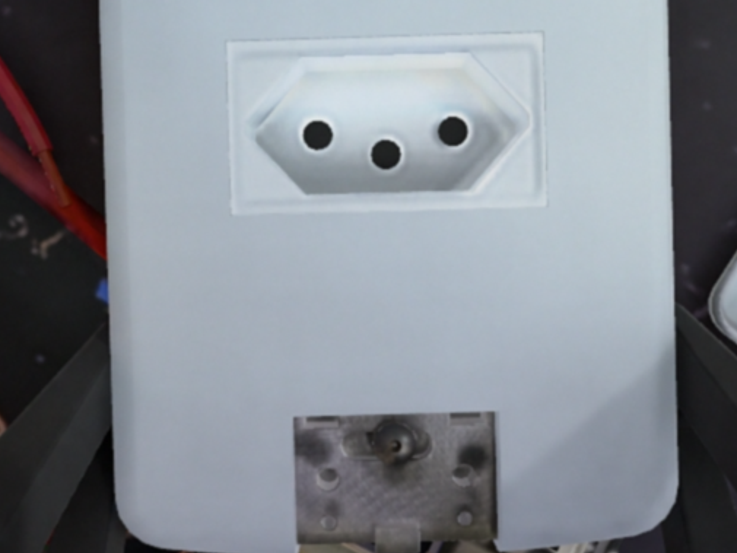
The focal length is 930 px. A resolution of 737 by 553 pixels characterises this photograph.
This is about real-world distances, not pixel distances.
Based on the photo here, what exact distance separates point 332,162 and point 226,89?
19 millimetres

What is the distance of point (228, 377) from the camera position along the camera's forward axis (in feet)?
0.41

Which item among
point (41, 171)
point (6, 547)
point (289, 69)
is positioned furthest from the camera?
point (41, 171)

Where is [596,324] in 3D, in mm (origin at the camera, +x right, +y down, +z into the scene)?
(30, 6, 125)

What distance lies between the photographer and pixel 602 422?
0.410 ft

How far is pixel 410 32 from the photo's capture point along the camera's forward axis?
12.4 cm

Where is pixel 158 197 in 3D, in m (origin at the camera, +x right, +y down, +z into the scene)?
(-0.028, -0.011, 0.124)

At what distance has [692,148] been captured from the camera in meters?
0.18

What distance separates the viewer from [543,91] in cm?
12.4

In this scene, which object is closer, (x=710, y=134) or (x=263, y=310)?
(x=263, y=310)

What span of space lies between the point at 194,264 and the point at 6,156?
73 millimetres

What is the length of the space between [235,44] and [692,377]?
0.07 metres

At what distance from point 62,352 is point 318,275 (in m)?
0.08

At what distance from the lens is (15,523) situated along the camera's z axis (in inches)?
3.80

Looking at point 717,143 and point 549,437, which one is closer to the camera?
point 549,437

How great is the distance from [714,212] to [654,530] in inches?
2.43

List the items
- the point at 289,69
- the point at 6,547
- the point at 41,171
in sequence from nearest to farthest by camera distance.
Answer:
the point at 6,547 → the point at 289,69 → the point at 41,171

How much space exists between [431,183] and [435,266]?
0.01 m

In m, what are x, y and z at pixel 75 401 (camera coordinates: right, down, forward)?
(-0.036, 0.016, 0.115)

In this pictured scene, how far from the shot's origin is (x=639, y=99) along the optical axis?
0.12 metres

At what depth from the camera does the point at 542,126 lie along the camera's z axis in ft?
0.41

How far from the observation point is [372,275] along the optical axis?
125 mm

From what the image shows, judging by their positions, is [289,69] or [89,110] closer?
[289,69]
